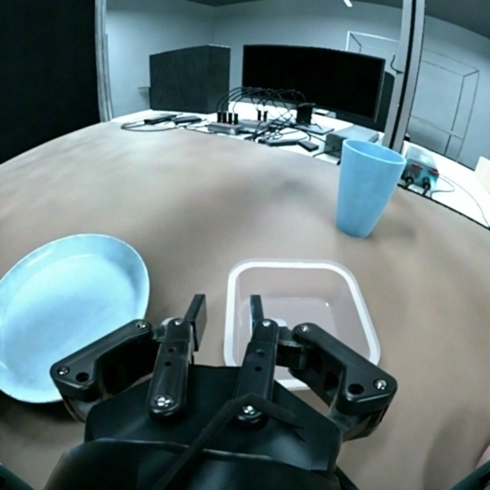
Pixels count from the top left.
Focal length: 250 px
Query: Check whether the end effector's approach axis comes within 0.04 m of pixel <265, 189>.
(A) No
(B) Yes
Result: (A)
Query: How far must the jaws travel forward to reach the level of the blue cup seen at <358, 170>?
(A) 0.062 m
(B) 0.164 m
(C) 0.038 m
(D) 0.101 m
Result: (D)
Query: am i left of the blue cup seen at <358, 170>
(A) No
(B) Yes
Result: (B)
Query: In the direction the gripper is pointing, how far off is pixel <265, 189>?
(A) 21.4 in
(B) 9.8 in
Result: (B)
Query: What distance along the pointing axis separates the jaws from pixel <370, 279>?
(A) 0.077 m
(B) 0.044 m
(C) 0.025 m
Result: (A)
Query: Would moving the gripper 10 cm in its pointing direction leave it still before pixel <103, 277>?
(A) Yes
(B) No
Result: (B)
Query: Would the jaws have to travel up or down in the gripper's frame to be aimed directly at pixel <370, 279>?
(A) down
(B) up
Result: (A)
